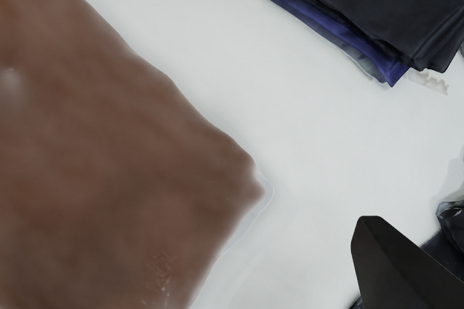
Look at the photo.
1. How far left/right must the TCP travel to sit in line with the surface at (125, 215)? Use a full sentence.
The horizontal offset in the image from the tool tip to the surface at (125, 215) is 3.5 centimetres left.
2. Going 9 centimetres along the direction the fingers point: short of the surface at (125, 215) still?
Yes.
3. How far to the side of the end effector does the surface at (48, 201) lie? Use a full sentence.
Centering the tool tip on the surface at (48, 201) calls for a sideways translation of 7.8 centimetres left.
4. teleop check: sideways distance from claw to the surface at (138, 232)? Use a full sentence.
The left/right gap between the gripper fingers and the surface at (138, 232) measures 2.8 centimetres left.
